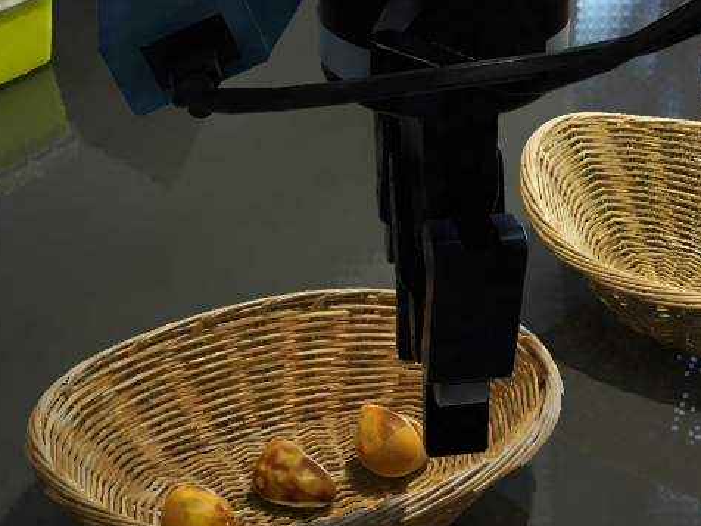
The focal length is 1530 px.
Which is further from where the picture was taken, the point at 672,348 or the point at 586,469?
the point at 672,348

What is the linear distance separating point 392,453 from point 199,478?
0.089m

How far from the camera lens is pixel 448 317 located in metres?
0.438

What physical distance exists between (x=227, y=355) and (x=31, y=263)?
0.201 metres

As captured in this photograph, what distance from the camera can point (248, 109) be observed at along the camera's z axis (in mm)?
341

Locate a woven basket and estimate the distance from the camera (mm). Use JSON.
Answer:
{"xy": [660, 304], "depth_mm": 715}

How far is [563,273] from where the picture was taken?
0.839m

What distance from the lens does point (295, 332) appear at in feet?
2.346

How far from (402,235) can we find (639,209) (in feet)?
1.322

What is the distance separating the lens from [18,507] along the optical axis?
0.678 m

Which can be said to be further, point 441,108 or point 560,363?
point 560,363

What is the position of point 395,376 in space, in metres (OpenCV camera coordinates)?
(0.021, 0.053, 0.718)

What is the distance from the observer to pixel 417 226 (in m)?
0.471

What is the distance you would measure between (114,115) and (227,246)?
198mm

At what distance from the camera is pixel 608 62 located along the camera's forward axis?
1.097 feet

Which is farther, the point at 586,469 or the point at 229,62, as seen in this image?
the point at 586,469

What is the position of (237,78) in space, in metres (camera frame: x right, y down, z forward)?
(-0.079, -0.128, 1.073)

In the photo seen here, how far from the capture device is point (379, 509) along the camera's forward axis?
58.5cm
